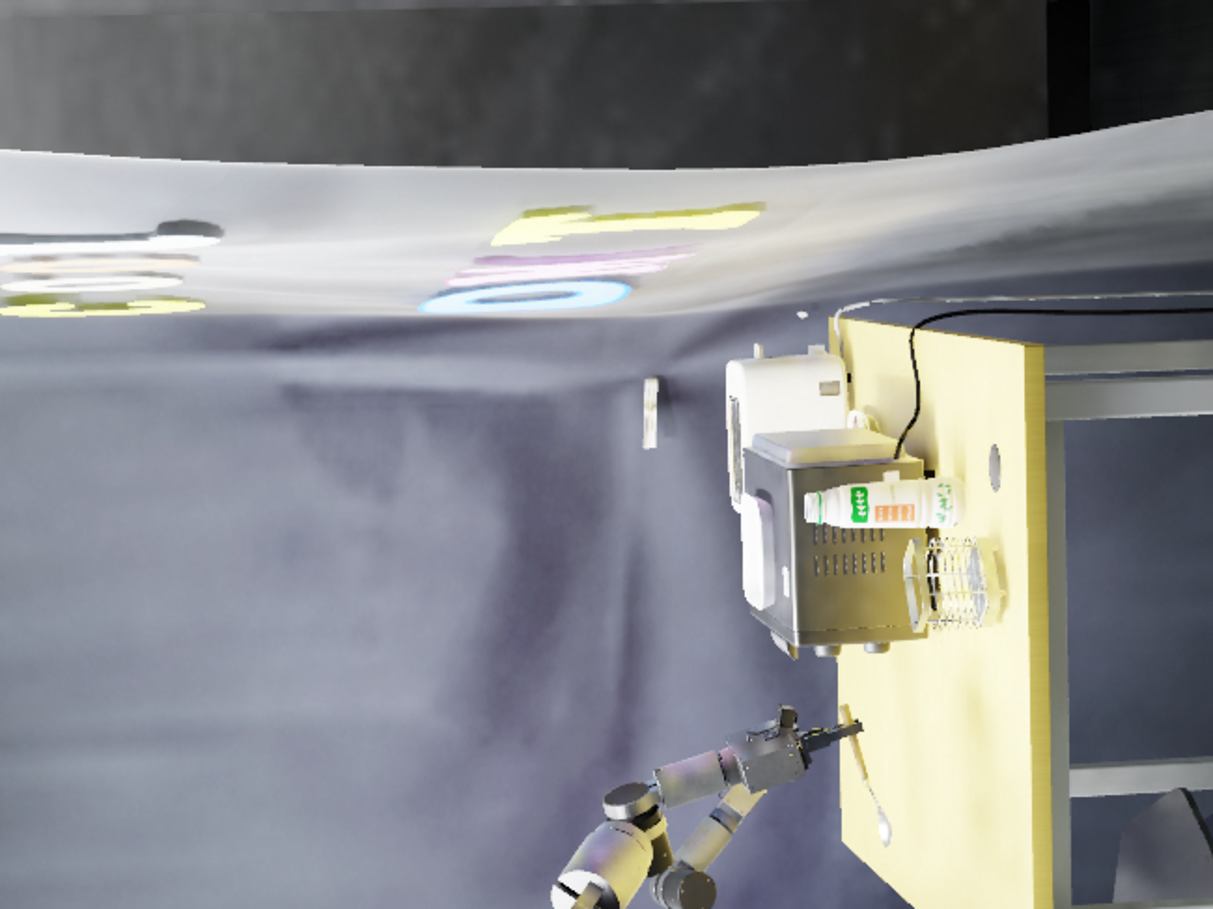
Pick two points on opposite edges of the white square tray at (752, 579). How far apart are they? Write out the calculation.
Physical size ≈ 15.4 cm
Edges: (756, 496), (760, 610)
Size in the image = √((760 - 756)² + (610 - 496)²) = 114 px
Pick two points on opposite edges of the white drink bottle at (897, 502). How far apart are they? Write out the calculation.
Physical size ≈ 20.1 cm
Edges: (804, 502), (966, 502)
Size in the image = 966 - 804 = 162 px
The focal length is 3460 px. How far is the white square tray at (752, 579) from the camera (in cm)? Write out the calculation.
Depth = focal length · physical size / size in the image = 3460 · 15.4 / 114 = 467.4 cm
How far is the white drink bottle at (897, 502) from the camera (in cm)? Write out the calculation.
Depth = focal length · physical size / size in the image = 3460 · 20.1 / 162 = 429.3 cm
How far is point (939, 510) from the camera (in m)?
4.276
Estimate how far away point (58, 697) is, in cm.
550.1
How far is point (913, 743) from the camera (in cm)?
467.5
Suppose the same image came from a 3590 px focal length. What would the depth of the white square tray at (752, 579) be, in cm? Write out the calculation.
Depth = focal length · physical size / size in the image = 3590 · 15.4 / 114 = 485.0 cm
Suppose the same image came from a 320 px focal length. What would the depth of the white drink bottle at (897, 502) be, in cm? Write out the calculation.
Depth = focal length · physical size / size in the image = 320 · 20.1 / 162 = 39.7 cm
